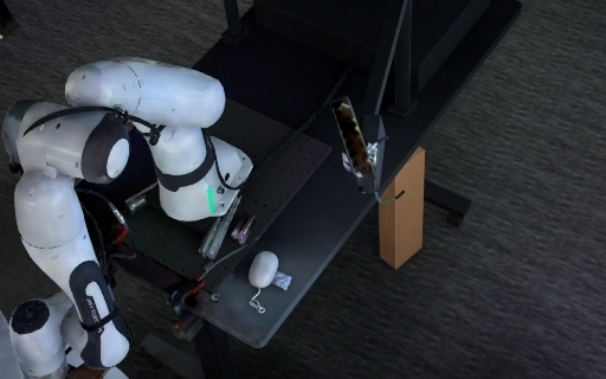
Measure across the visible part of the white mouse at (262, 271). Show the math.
Real size ≈ 12.4 cm
Edges: (252, 306), (269, 251)
Size in pixels = √((269 - 252)² + (306 - 251)²) = 58 px
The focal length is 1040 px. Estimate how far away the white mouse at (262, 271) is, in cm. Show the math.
Depth = focal length × real size / size in pixels = 1040 × 12.4 / 58 = 222.3 cm
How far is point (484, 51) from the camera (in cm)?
252.5
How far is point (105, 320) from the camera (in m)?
1.829
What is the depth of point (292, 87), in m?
2.507
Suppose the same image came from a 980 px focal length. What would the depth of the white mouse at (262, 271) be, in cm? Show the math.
Depth = focal length × real size / size in pixels = 980 × 12.4 / 58 = 209.5 cm
